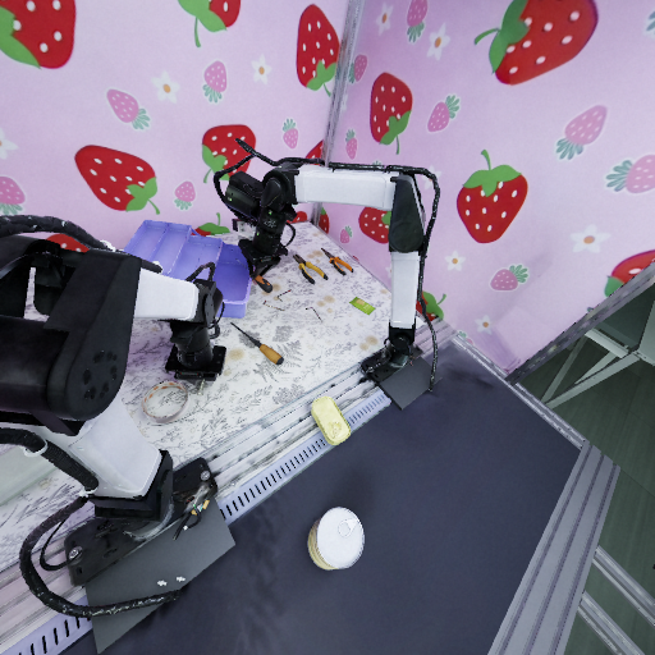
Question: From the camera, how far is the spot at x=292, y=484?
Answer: 52.0 centimeters.

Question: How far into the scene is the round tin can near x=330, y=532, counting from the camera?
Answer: 41.4 centimeters.

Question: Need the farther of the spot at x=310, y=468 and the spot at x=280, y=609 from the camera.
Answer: The spot at x=310, y=468.

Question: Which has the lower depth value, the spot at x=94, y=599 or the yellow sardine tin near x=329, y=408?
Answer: The spot at x=94, y=599.

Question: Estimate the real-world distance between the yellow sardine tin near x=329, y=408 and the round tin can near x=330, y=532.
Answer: 23.9 centimeters.

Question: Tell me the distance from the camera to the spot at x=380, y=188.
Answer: 46.0 centimeters.

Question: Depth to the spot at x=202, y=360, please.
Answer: 51.6 centimeters.

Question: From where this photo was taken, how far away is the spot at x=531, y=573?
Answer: 51.6 centimeters.

